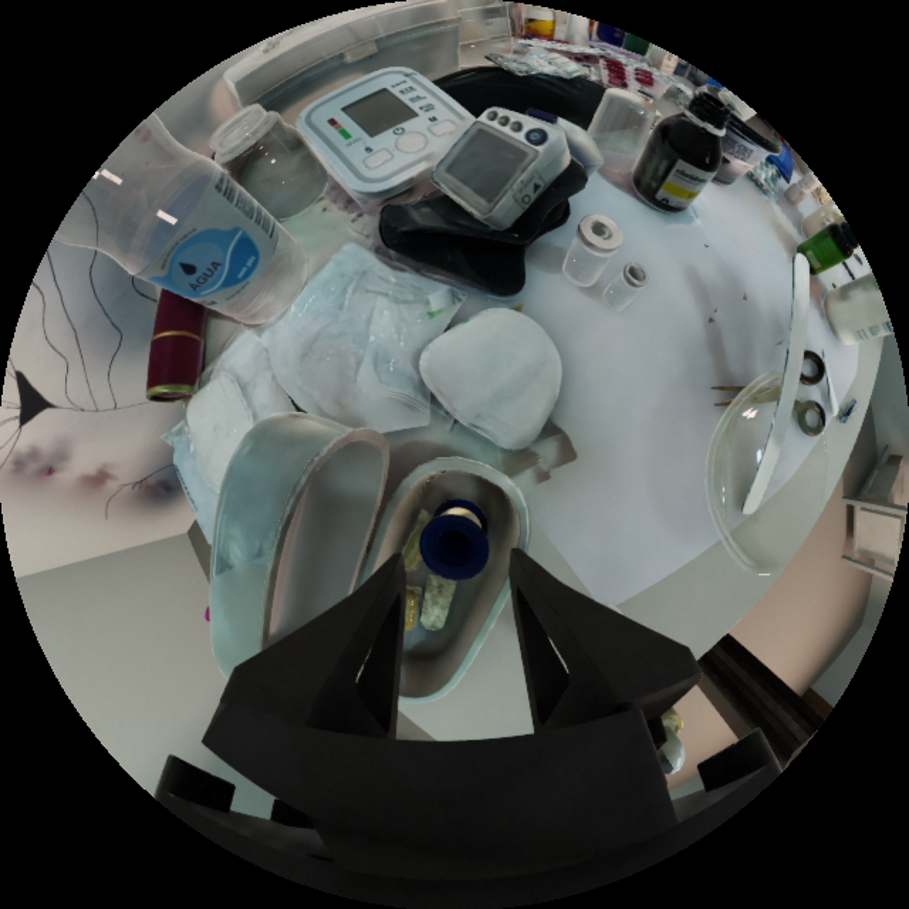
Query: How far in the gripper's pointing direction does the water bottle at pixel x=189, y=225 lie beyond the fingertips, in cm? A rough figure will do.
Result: 2 cm
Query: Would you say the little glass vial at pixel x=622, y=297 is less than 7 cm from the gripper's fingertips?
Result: no
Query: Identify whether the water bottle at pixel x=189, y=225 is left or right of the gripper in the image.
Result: left
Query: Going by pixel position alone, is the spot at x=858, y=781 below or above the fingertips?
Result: below
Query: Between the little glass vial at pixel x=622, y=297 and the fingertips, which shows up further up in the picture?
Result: the little glass vial at pixel x=622, y=297
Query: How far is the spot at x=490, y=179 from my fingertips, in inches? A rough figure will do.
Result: 7 in
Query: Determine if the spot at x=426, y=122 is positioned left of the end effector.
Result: yes
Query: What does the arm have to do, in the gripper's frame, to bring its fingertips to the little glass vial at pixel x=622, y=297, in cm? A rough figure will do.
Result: 9 cm right / 10 cm up / 7 cm forward
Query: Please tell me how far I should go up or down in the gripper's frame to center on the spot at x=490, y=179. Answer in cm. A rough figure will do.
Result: 16 cm up
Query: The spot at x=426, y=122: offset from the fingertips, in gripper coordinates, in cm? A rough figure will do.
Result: 2 cm left / 24 cm up / 12 cm forward
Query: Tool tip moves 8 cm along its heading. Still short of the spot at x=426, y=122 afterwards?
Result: yes
